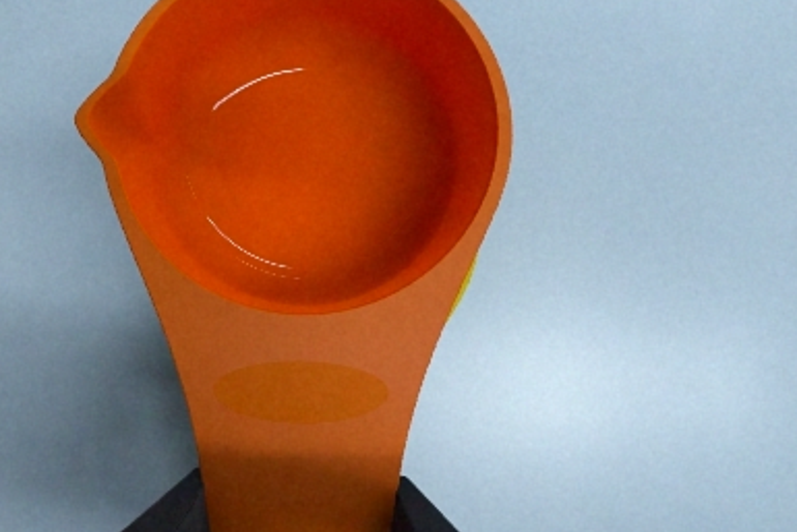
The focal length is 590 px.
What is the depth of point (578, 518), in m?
0.19
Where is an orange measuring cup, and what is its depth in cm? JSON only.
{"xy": [266, 218], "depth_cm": 13.1}
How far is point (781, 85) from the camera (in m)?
0.22
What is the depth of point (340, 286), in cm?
12.4
